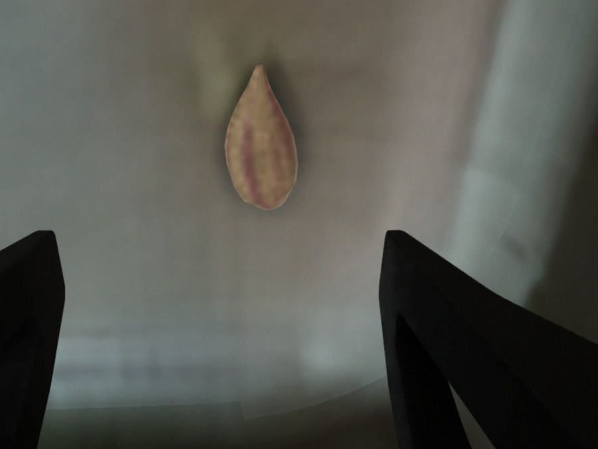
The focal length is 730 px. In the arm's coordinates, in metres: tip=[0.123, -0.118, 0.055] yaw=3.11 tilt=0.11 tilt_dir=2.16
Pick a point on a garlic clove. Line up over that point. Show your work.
Garlic clove: at (267, 154)
Where the gripper would land: (214, 96)
Offset right in the picture: about 0.011 m
Offset up in the picture: about -0.006 m
Picture right, in the arm's axes = (cos(yaw), sin(yaw)) = (cos(3.11), sin(3.11)) = (-1.000, 0.032)
Picture up, in the arm's axes = (-sin(yaw), cos(yaw)) = (-0.032, -1.000)
Move = offset right * picture right + offset up * picture up = 0.011 * (-1.000, 0.032) + (-0.006) * (-0.032, -1.000) = (-0.011, 0.006) m
New position = tip + move = (0.123, -0.118) + (-0.011, 0.006) = (0.112, -0.112) m
Distance to move = sqrt((-0.011)^2 + 0.006^2) = 0.013 m
Lined up before the move (within 0.02 m)? 0.013 < 0.02, so yes
